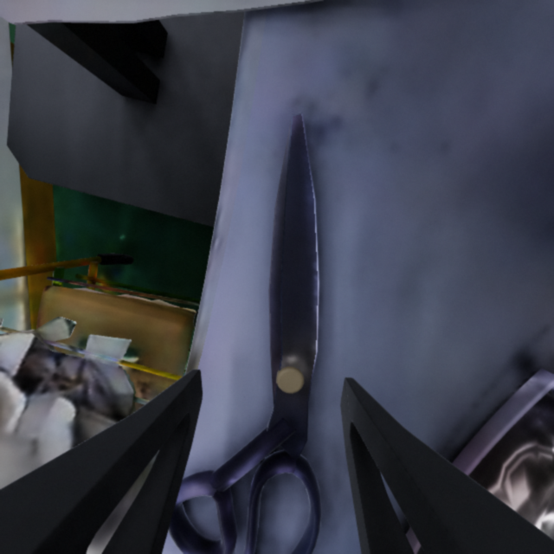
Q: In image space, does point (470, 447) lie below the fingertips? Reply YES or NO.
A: YES
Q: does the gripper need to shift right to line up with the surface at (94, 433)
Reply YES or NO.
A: NO
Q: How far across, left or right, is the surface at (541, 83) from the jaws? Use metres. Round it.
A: 0.10 m to the right
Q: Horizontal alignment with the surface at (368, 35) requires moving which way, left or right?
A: right
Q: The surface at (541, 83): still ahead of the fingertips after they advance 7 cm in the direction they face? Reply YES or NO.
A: NO
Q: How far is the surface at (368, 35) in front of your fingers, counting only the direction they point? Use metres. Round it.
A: 0.06 m
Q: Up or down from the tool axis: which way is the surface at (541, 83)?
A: up
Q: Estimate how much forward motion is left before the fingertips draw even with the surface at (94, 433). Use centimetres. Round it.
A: 17 cm
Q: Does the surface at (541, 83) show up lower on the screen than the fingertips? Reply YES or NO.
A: NO
